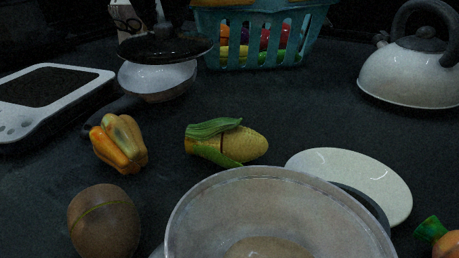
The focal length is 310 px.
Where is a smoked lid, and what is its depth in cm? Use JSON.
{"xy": [173, 46], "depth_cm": 34.7}
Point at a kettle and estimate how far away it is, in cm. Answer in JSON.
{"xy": [396, 90], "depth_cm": 37.2}
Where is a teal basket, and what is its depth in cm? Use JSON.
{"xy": [290, 3], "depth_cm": 43.9}
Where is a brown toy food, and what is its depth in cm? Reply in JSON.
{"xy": [96, 229], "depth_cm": 19.4}
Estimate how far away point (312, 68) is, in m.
0.524
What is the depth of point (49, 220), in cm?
25.4
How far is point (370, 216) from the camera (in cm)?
17.2
